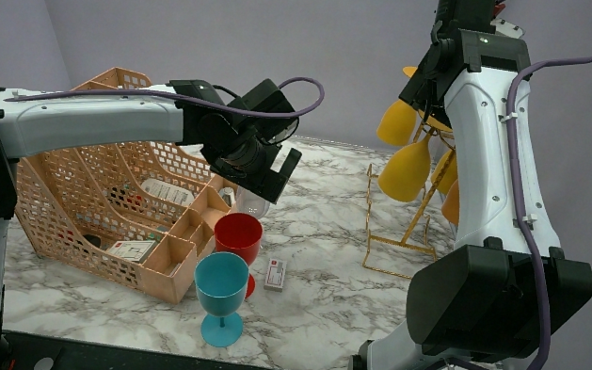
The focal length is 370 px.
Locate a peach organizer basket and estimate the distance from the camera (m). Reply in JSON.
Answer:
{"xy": [190, 233], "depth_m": 0.789}

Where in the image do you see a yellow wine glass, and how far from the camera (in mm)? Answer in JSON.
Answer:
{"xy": [394, 120], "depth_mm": 864}

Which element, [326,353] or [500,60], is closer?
[500,60]

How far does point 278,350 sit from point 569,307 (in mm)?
501

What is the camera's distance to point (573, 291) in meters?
0.260

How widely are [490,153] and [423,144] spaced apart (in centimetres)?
35.9

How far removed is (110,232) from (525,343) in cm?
76.7

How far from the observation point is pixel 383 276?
81.6cm

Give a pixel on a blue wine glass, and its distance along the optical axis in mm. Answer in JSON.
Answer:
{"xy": [228, 275], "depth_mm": 636}

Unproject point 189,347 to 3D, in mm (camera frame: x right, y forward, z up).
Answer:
(-186, 645, -285)

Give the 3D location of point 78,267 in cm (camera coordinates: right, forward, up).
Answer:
(-43.1, 72.9, -16.4)

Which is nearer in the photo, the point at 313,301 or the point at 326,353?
the point at 326,353

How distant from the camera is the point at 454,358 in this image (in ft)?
1.147

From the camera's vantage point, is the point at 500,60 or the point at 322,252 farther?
the point at 322,252

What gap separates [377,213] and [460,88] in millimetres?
640

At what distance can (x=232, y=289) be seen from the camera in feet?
2.106

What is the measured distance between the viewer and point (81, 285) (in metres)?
0.707

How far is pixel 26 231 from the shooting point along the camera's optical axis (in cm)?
70.5

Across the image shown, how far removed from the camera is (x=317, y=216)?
3.056ft

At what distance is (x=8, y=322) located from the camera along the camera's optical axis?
638 millimetres

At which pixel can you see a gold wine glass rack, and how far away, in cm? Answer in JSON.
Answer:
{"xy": [418, 213], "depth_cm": 76.1}
